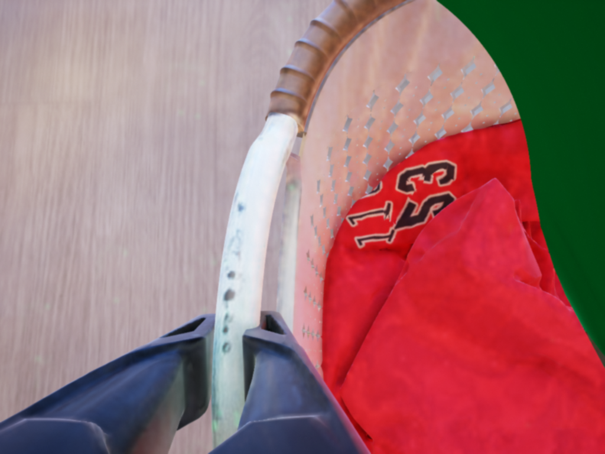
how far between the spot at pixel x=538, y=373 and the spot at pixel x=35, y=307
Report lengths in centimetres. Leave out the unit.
26.8
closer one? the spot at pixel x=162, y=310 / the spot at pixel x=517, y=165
spot at pixel x=517, y=165
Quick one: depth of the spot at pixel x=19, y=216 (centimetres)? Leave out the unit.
30.8
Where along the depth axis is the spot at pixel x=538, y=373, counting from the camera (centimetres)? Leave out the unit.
18.8
